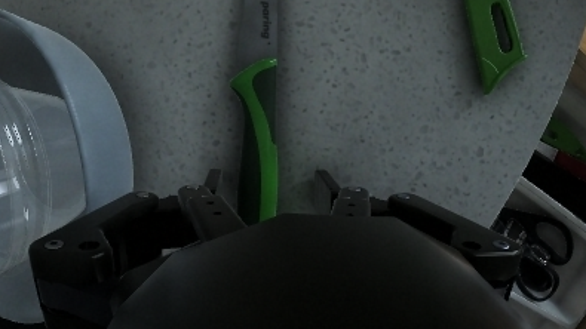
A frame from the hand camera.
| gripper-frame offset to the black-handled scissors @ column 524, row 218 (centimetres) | 25.6 to the right, then 7.0 down, then 8.6 forward |
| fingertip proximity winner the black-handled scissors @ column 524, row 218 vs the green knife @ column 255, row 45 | green knife |
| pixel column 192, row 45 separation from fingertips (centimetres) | 8.5 |
